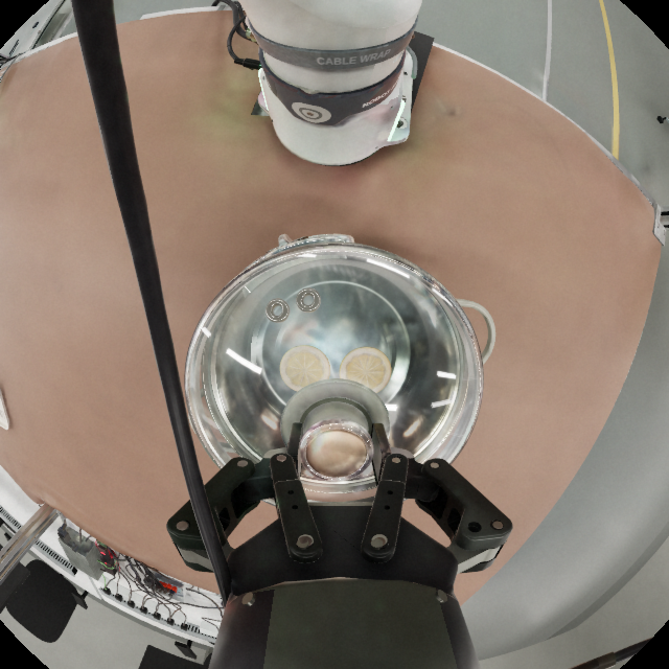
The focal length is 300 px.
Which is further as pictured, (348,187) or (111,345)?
(111,345)

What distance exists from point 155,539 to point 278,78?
814 millimetres

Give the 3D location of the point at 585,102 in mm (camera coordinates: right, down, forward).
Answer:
(1319, -1215, 850)

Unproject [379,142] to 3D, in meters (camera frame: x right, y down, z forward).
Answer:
(0.051, -0.214, 0.288)

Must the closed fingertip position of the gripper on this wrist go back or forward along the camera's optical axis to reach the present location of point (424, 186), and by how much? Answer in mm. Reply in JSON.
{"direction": "forward", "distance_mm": 144}

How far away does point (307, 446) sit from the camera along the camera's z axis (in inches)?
6.53

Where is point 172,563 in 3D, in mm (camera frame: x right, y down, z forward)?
(-391, 555, 510)

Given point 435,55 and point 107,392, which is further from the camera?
point 107,392

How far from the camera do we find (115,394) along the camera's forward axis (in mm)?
401

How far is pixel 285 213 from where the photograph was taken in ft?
1.121

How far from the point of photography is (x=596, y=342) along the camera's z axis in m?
0.379

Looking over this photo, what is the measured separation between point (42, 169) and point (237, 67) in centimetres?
40.4

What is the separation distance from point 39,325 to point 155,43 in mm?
536

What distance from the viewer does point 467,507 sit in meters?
0.103

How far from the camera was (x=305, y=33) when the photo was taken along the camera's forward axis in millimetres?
105

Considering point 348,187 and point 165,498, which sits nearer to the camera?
point 348,187

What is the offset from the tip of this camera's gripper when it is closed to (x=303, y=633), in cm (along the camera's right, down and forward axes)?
(-0.7, -0.1, -14.7)

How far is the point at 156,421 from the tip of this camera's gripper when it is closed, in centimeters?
36.8

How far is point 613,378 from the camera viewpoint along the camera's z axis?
15.60 inches

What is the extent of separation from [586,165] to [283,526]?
58.5cm

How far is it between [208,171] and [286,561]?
1.323ft

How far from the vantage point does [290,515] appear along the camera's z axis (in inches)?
3.88

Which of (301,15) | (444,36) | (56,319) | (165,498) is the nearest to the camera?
(301,15)

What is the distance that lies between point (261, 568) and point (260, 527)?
1.576 ft

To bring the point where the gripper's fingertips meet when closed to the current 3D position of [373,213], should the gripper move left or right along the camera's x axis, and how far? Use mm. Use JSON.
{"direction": "right", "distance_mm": 46}

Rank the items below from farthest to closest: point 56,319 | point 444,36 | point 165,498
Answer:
point 444,36 > point 165,498 > point 56,319

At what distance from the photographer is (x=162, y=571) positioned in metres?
0.524
